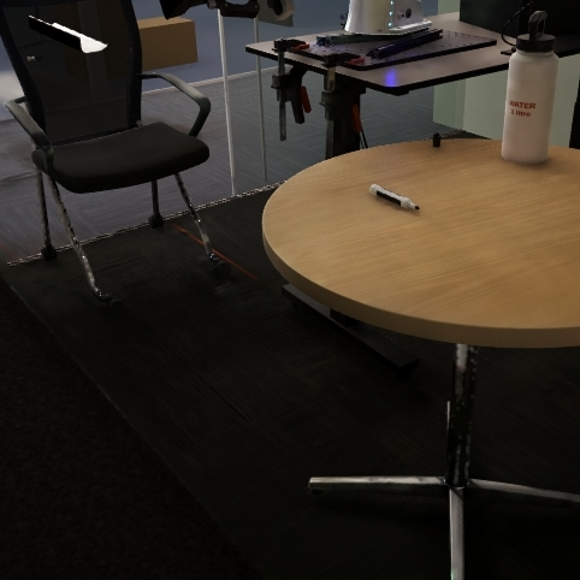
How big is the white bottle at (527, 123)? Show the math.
Real size ≈ 21.2 cm
Endpoints: (524, 163), (535, 52)
Apparent size = √((535 - 524)² + (163 - 52)²) = 112 px
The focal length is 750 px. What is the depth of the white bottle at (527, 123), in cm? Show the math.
Distance from the camera = focal length · real size / apparent size = 750 · 21.2 / 112 = 142.0 cm
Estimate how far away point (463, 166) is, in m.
1.479
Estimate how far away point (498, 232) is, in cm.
120.5
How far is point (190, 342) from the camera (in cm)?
220.5
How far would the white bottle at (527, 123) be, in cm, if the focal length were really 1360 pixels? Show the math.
Distance from the camera = focal length · real size / apparent size = 1360 · 21.2 / 112 = 257.4 cm
